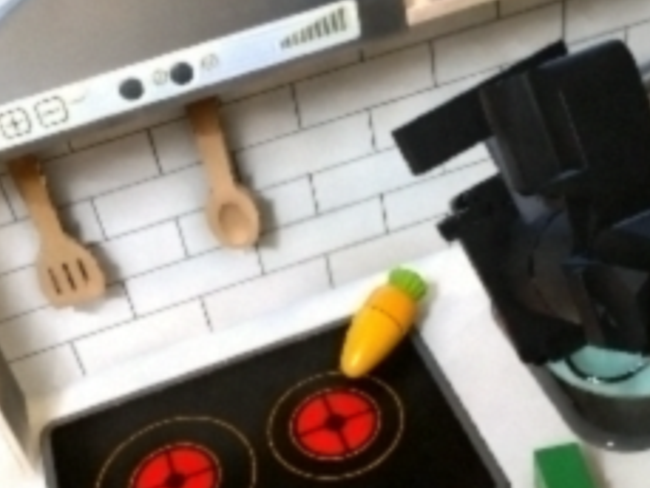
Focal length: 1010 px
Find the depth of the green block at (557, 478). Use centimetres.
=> ~57.9 cm.
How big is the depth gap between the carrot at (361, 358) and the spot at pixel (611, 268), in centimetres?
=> ~32.9 cm.
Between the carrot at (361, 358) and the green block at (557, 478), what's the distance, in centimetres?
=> ~16.3 cm.
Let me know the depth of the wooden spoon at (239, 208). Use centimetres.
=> ~68.0 cm.
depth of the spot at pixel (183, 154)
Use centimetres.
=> ~67.0 cm.
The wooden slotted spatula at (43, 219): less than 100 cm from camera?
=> Yes.
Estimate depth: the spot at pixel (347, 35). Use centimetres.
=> ~54.1 cm.
